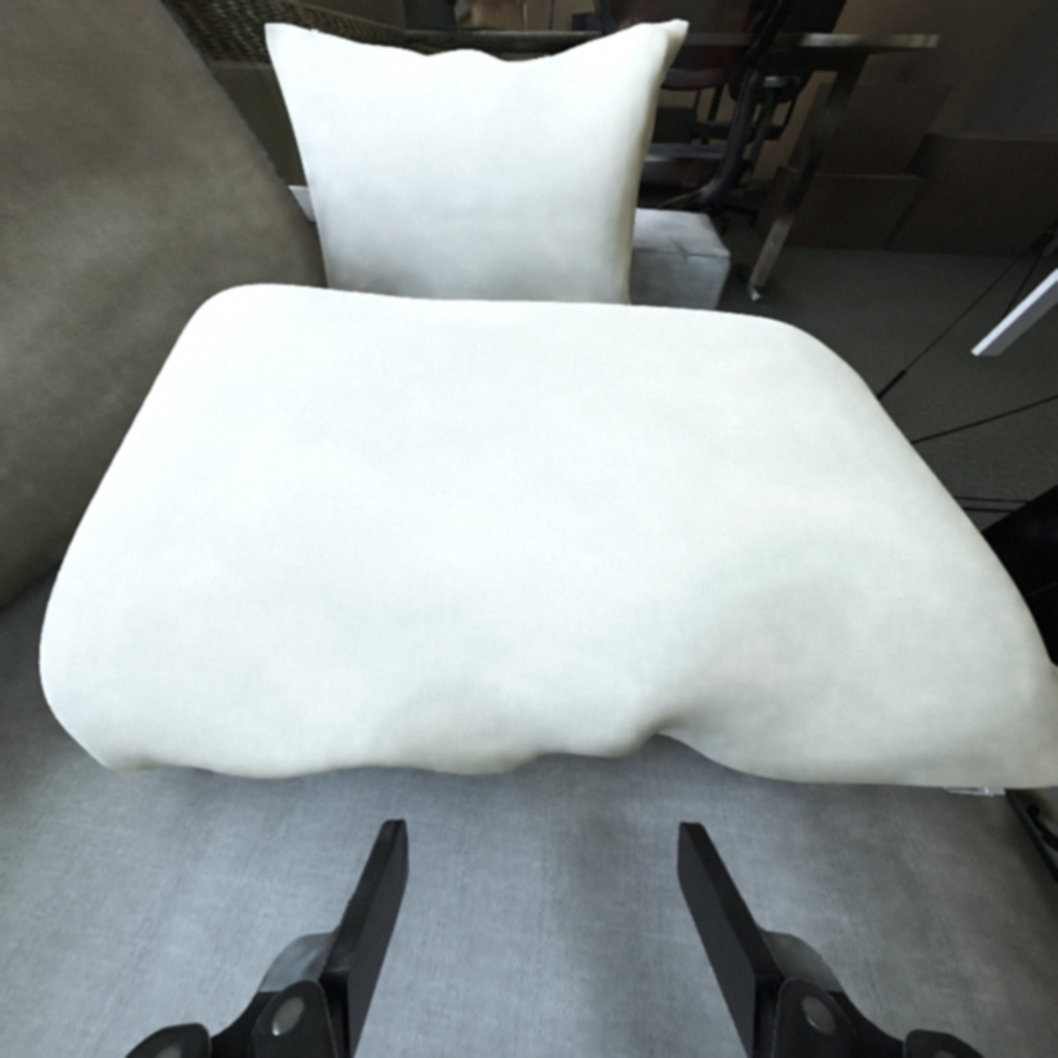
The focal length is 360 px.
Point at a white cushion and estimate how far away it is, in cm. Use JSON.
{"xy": [602, 473], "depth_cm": 13.4}
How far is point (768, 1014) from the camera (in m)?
0.072
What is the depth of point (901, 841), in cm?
16.8
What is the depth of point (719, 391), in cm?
15.2
